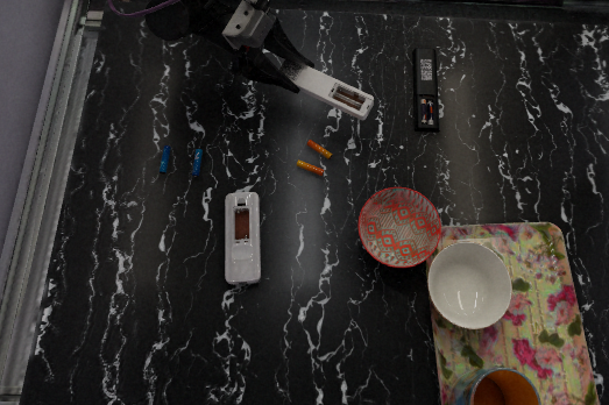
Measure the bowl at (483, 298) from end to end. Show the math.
Physical size ≈ 11.6 cm
Endpoints: (469, 242), (469, 329)
Size in the image = 329 - 242 = 87 px
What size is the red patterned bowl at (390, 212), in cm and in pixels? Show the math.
Physical size ≈ 11.7 cm
Endpoints: (358, 227), (441, 227)
Size in the image = 441 - 358 = 83 px
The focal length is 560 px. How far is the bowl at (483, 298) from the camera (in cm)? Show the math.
Depth = focal length * physical size / size in the image = 560 * 11.6 / 87 = 74.7 cm
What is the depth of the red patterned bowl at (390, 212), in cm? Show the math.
Depth = focal length * physical size / size in the image = 560 * 11.7 / 83 = 78.9 cm
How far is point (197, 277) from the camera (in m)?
0.80
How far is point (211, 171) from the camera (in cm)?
86.3
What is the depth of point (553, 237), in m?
0.85
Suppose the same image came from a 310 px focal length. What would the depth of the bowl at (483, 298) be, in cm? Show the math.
Depth = focal length * physical size / size in the image = 310 * 11.6 / 87 = 41.3 cm
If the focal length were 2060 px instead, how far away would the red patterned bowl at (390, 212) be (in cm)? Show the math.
Depth = focal length * physical size / size in the image = 2060 * 11.7 / 83 = 290.4 cm
